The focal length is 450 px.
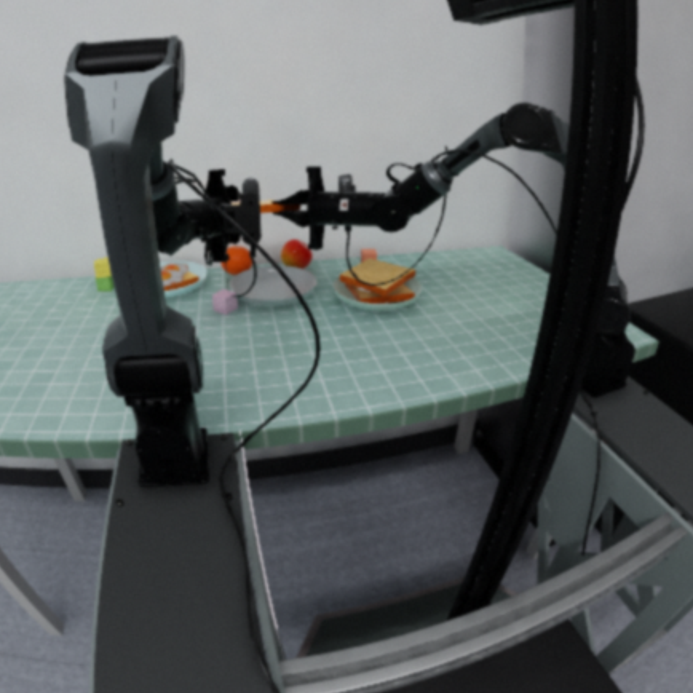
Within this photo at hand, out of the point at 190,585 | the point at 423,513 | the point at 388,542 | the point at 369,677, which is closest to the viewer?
the point at 369,677

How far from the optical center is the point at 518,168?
3.681 ft

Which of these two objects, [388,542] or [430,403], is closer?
[430,403]

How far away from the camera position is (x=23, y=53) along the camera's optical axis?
26.39 inches

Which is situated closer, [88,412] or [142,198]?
[142,198]

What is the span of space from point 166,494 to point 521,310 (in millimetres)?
725

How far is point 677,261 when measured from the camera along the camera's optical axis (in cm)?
153.4

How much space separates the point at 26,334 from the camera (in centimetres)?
72.3

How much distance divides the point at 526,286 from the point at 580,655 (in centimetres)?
77.0

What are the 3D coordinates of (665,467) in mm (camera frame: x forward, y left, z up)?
(467, -396, -176)

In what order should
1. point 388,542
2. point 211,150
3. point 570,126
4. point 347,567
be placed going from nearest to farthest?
point 570,126 → point 211,150 → point 347,567 → point 388,542

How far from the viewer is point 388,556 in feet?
3.901

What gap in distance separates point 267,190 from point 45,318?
0.578 metres

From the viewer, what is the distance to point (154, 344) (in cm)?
39.9

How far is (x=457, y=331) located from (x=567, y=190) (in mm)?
563

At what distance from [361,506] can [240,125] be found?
112.0 cm

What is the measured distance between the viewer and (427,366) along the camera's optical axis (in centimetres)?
70.4

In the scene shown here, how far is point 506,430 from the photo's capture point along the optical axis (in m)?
1.402

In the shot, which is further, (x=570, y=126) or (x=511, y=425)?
(x=511, y=425)

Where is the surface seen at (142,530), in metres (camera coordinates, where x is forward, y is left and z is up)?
(0.409, 0.203, -0.197)

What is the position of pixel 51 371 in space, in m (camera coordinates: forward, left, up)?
(0.637, 0.479, -0.064)

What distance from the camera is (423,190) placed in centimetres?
62.5

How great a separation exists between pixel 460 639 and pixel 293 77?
1034 mm
